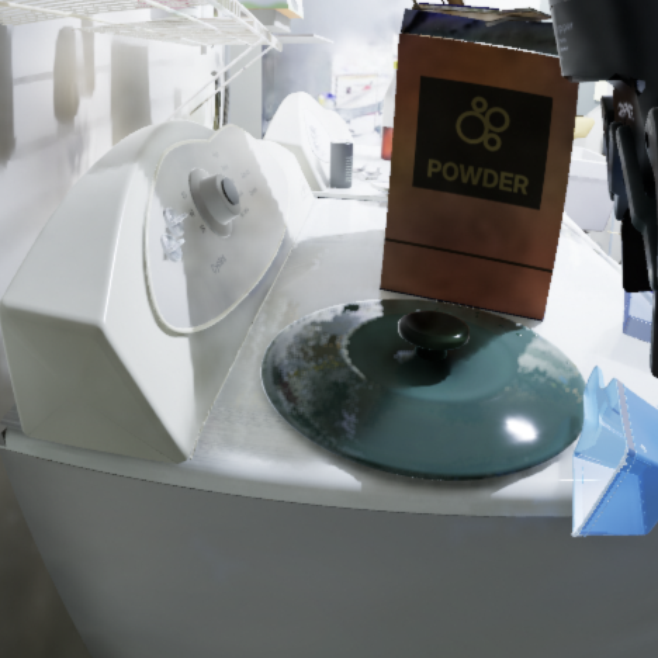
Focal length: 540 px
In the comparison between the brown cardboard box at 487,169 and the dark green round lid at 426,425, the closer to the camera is the dark green round lid.
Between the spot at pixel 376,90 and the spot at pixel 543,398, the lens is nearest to the spot at pixel 543,398.
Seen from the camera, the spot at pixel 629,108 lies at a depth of 182 millimeters.
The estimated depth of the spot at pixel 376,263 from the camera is 604 millimeters.
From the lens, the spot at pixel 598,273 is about 615 millimeters away.
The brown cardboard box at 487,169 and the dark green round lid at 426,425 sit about 252 millimeters from each other.
